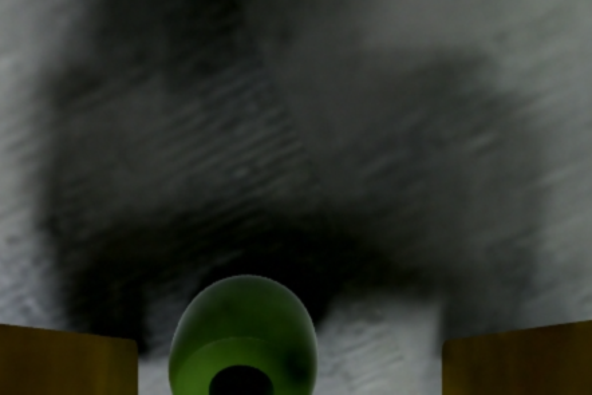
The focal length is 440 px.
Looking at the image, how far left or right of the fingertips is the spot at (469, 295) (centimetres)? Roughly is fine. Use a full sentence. The TCP must translate sideways to align with the spot at (469, 295), by 4 cm to the right.
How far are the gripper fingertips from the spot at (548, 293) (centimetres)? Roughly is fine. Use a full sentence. Right now, the spot at (548, 293) is 6 cm from the gripper tips.
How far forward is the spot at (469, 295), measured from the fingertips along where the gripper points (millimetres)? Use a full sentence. For the fingertips to be even with the spot at (469, 295), the arm must advance 6 mm.
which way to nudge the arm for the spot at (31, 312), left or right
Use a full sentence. Relative to my fingers, the spot at (31, 312) is on my left.
